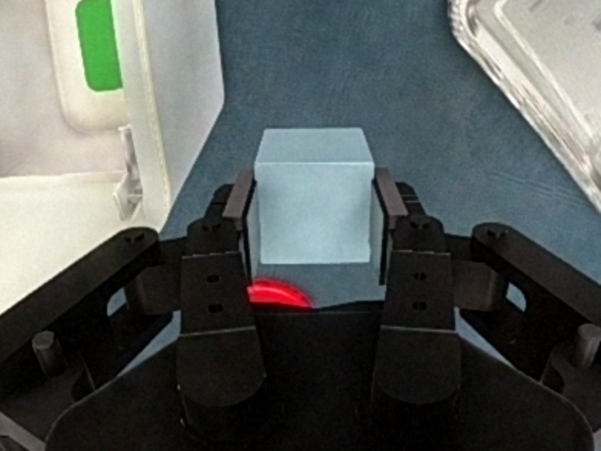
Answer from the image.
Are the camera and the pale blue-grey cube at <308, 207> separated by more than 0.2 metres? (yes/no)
No

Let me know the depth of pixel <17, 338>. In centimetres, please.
Around 7.7 centimetres.

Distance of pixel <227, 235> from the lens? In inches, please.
Maybe 4.4 inches.

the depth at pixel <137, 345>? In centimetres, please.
10.8 centimetres from the camera.

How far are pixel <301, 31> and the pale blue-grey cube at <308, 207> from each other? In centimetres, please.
20.5 centimetres or so.

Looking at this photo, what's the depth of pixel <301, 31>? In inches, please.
It's about 12.2 inches away.

